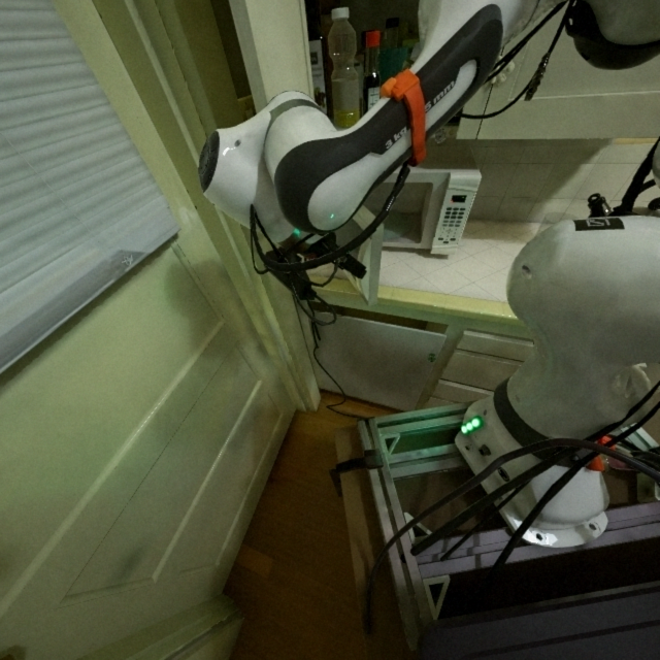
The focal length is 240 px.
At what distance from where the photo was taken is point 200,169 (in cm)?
29.9

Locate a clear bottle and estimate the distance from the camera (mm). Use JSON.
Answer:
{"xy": [349, 92], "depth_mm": 645}

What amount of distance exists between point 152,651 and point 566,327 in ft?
3.583

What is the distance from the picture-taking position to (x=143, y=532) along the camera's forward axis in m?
0.601

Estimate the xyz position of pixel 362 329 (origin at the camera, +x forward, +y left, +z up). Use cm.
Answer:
(93.1, -12.5, 0.2)

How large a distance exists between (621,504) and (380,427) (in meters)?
0.405

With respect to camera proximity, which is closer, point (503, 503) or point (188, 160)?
point (503, 503)

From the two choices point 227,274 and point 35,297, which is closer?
point 35,297

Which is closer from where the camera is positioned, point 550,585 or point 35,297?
point 35,297

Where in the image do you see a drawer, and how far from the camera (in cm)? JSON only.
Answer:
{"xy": [468, 339], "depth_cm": 78.1}

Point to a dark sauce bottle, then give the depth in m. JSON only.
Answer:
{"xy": [369, 95], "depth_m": 0.629}

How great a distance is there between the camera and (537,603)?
0.237 meters

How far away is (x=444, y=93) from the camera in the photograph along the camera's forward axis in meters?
0.227

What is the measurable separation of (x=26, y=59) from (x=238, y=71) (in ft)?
1.092

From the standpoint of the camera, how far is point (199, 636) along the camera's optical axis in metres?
0.725

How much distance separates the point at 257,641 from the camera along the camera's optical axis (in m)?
0.915

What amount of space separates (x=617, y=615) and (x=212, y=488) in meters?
0.934

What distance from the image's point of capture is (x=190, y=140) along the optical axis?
46.2 centimetres

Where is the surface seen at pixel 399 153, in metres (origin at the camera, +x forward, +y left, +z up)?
(0.255, -0.074, 0.187)

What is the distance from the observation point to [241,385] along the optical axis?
89.9cm
